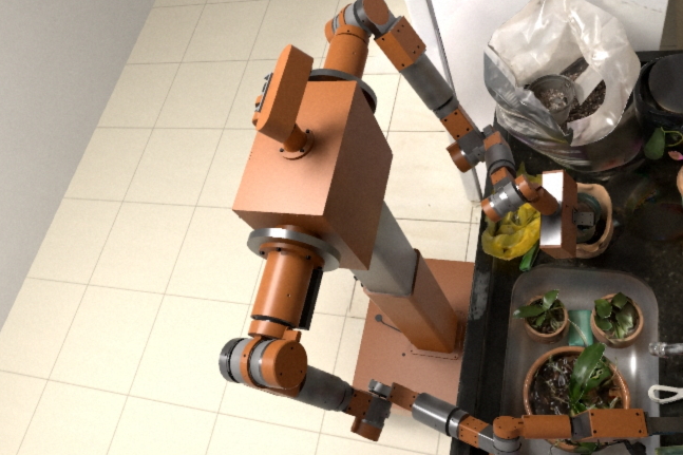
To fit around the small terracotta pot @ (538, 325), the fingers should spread 0.11 meters.
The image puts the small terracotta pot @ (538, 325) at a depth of 1.34 meters.
